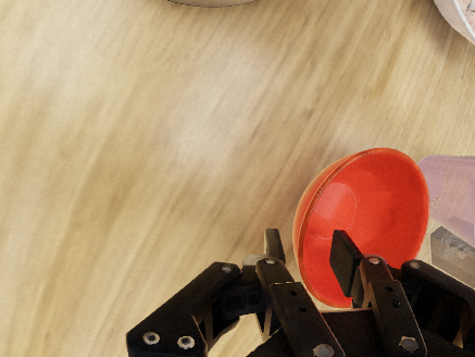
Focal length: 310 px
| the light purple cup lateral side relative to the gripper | Right. |
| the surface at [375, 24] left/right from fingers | Right by 69 mm. |
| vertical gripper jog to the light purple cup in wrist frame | Up by 18 mm. |
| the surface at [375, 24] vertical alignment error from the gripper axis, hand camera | Up by 148 mm. |
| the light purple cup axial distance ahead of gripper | 14 mm. |
